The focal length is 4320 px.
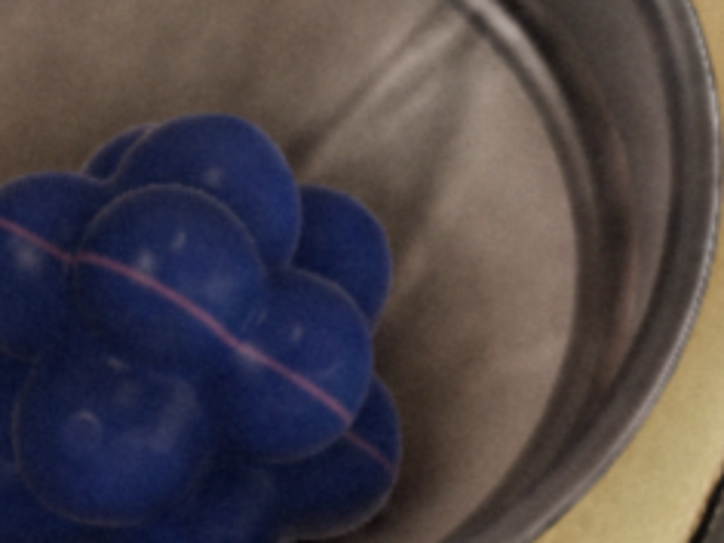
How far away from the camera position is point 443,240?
16.59 inches

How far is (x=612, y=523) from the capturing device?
1.350 feet

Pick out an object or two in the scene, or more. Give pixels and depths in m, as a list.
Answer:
- blue grapes (176, 348): 0.383 m

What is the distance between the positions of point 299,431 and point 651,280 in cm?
3.7

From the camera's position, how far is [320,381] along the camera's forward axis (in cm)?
38.6

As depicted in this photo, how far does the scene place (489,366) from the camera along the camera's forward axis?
1.366ft

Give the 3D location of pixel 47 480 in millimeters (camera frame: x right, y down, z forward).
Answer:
(-28, 19, 387)

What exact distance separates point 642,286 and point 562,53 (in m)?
0.031

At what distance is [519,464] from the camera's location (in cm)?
41.2

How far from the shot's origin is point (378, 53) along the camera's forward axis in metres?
0.429

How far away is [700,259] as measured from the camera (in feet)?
1.279

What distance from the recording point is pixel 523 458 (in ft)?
1.354

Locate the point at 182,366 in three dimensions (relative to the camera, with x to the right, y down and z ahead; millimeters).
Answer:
(-16, 8, 386)
